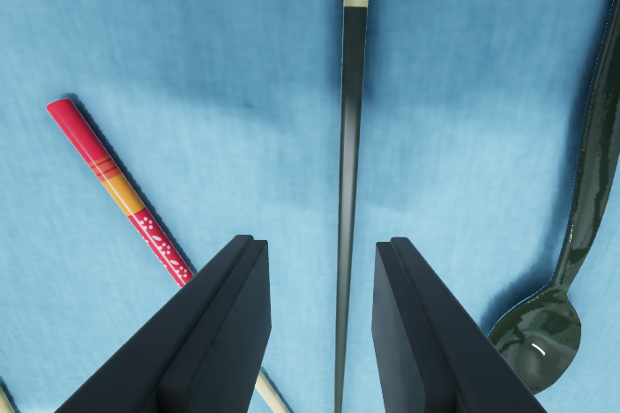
Q: how far to the black chopstick at pixel (350, 52) from gripper tips in each direction
I need it in millimetres. Format: JSON Count right and up and forward as positive.
A: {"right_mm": 7, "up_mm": 52, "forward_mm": 24}
Q: How far from the camera would you say the black spoon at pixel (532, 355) is, in millimetres? Format: JSON
A: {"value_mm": 132}
Q: Give me the depth of the red floral chopstick at pixel (60, 114). I need it in millimetres. Format: JSON
A: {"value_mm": 88}
